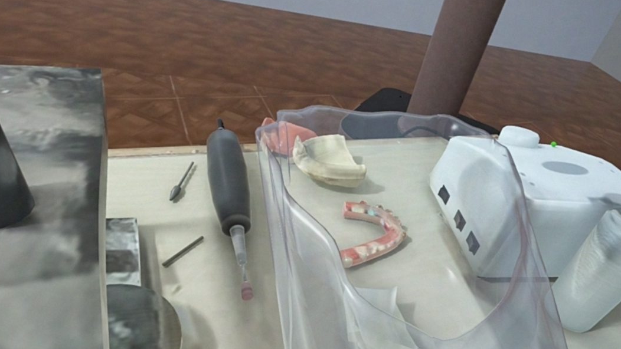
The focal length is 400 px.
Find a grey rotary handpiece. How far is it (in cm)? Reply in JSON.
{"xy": [232, 173], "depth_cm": 29.6}
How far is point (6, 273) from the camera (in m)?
0.091
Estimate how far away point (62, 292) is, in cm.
9.1
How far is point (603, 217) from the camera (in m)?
0.252
